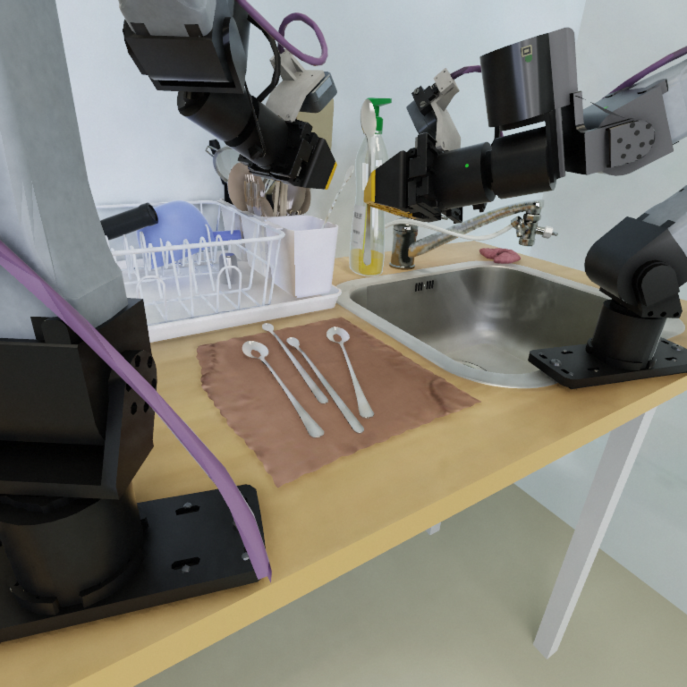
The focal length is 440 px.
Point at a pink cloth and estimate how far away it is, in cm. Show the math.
Position in the image: (500, 258)
Endpoints: (484, 255), (519, 255)
Size in pixels = 519 - 484 = 35 px
True size ≈ 7.1 cm
Depth = focal length × true size / size in pixels = 440 × 7.1 / 35 = 89.3 cm
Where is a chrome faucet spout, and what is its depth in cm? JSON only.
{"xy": [531, 215], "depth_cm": 67.3}
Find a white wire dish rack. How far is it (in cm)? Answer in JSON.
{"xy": [131, 256], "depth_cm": 61.3}
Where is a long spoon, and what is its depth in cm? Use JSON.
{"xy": [369, 111], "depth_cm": 53.0}
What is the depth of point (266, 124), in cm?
46.4
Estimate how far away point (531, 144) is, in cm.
39.3
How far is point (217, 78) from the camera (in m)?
0.37
